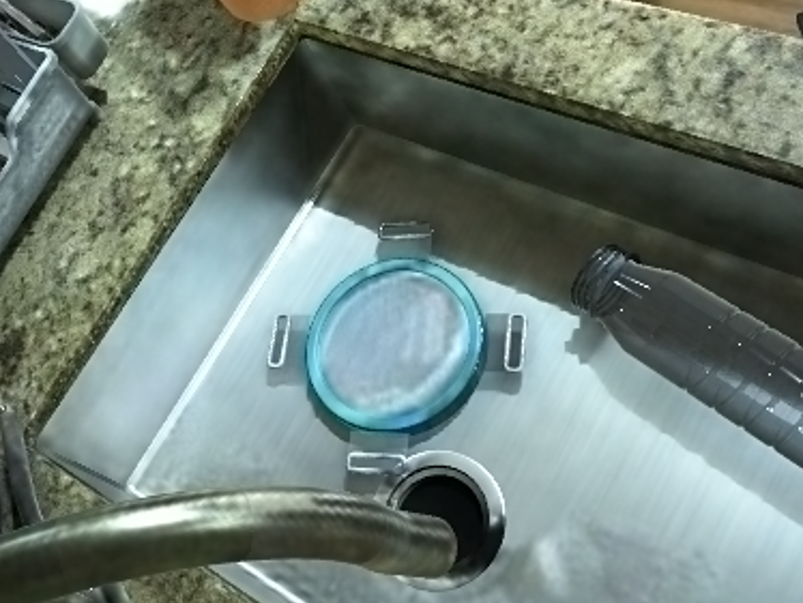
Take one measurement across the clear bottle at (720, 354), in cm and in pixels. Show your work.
Actual size ≈ 6.7 cm
Endpoints: (693, 396), (748, 313)
Size in pixels = √((748 − 693)² + (396 − 313)²) = 100 px
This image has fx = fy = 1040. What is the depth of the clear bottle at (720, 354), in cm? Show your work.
Depth = focal length × actual size / size in pixels = 1040 × 6.7 / 100 = 69.7 cm
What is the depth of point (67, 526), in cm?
29.9
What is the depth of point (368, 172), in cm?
94.1
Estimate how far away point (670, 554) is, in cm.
70.3
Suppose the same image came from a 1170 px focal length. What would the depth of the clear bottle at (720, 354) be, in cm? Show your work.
Depth = focal length × actual size / size in pixels = 1170 × 6.7 / 100 = 78.4 cm
